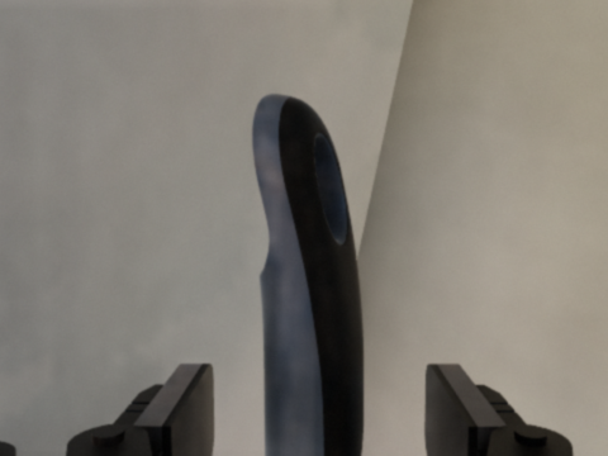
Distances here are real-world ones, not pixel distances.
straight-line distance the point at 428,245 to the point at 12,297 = 31.6 centimetres
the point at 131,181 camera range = 20.3 centimetres
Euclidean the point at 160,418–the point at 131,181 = 11.4 centimetres
